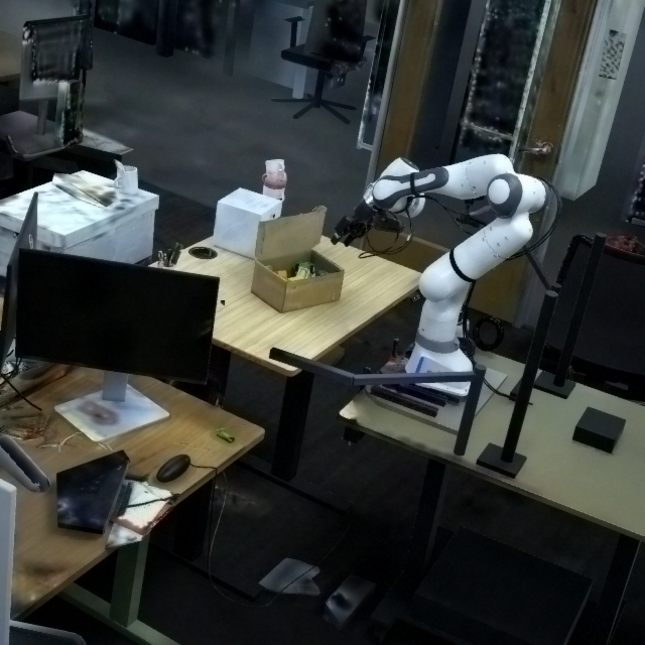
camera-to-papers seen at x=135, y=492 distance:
10.0 ft
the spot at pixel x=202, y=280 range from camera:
10.3 ft
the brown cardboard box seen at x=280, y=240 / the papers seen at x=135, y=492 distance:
3.3 ft
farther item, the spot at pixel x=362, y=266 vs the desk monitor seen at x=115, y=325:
the spot at pixel x=362, y=266
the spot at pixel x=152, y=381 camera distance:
11.7 ft
